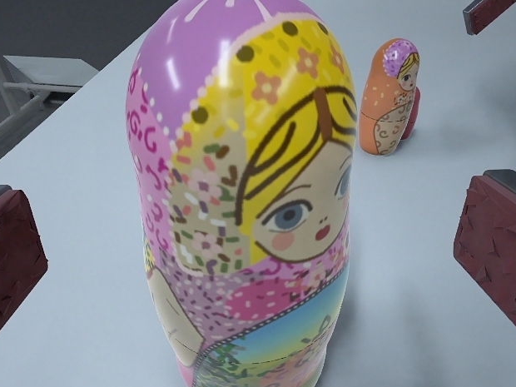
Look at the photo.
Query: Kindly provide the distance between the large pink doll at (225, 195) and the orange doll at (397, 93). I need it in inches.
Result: 10
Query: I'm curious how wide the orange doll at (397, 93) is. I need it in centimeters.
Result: 4
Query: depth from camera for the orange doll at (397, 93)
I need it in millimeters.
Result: 311
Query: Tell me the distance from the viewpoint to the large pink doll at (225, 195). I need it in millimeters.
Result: 95
